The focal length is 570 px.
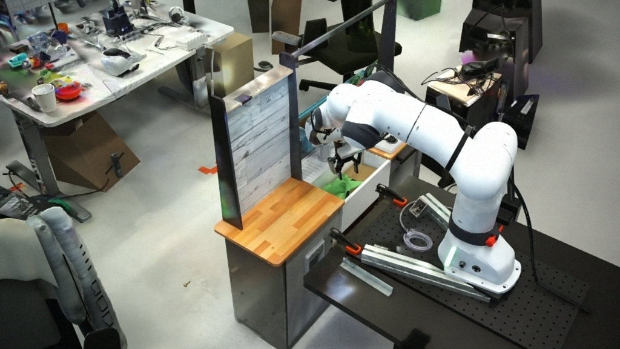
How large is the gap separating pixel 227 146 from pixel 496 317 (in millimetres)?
910

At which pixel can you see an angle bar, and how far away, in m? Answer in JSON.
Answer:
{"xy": [353, 267], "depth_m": 1.607}

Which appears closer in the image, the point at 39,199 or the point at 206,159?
the point at 39,199

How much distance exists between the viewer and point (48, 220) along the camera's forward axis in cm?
143.1

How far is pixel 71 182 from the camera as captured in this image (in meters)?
3.019

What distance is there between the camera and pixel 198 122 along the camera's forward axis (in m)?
3.501

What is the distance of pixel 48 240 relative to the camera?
141.1 cm

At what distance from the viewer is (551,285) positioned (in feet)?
5.093

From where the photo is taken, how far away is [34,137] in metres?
2.690

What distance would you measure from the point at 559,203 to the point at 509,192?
1326mm

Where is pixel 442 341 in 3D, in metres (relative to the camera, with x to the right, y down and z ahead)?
(0.335, 0.420, 1.425)

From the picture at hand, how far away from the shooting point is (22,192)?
9.596 feet

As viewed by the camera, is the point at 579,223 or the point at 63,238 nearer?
the point at 63,238

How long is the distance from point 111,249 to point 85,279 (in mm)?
1123

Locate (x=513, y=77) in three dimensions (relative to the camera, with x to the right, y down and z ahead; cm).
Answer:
(123.6, -58.7, 344.1)

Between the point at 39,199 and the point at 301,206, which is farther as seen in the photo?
the point at 39,199

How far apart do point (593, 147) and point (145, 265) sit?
8.481 feet

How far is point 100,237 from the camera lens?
2.716 metres
